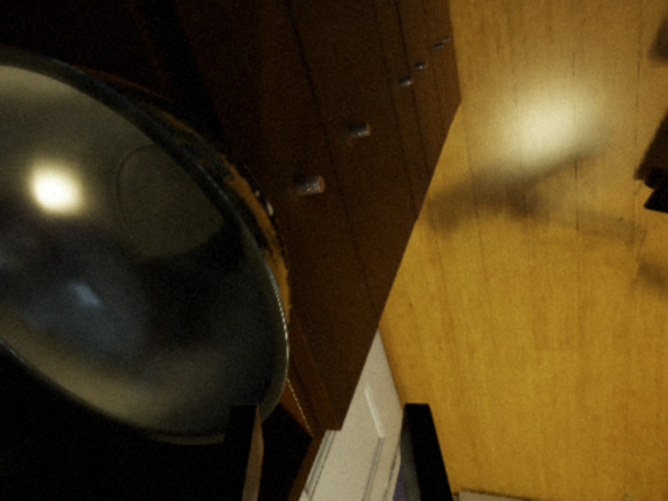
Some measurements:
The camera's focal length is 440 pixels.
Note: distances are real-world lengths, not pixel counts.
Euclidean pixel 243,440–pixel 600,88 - 128 cm
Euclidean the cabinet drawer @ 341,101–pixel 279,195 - 15 cm
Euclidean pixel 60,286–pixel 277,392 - 17 cm
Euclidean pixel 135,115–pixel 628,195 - 138 cm
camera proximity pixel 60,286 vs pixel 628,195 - pixel 60,286
